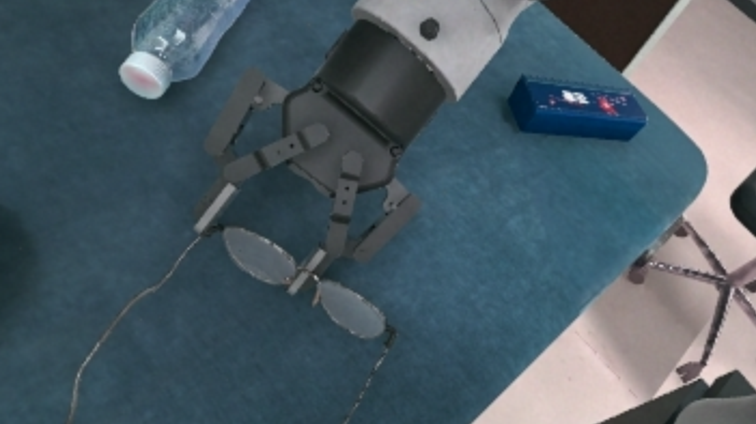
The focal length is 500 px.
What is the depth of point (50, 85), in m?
0.384
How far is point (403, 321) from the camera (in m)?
0.381
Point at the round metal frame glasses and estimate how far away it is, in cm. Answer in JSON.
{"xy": [266, 259], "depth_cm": 33.4}
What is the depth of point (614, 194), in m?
0.559
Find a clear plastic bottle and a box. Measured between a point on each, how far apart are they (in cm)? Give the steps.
Clear plastic bottle: at (192, 1), depth ≈ 41.5 cm
Box: at (606, 110), depth ≈ 57.1 cm
Gap across the image ≈ 39.7 cm
Depth gap = 57.1 − 41.5 = 15.6 cm
Distance = √(gap across the image² + depth gap²) = √(39.7² + 15.6²) = 42.7 cm
